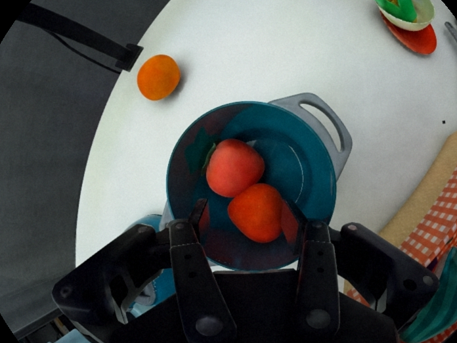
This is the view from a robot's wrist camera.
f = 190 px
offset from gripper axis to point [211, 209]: Left: 31 millimeters, down: 19 millimeters.
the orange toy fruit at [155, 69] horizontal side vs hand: Left.
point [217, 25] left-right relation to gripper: Left.
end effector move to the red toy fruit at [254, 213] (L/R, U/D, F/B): Right: 8 millimeters, down: 7 millimeters, forward: 9 millimeters.
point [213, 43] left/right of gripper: Left.
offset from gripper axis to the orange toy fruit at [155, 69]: Left: 94 millimeters, up: 127 millimeters.
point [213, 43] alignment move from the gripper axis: Left: 36 millimeters, up: 170 millimeters.
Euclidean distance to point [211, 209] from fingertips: 56 millimeters.
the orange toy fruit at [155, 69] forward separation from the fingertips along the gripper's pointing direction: 69 millimeters.
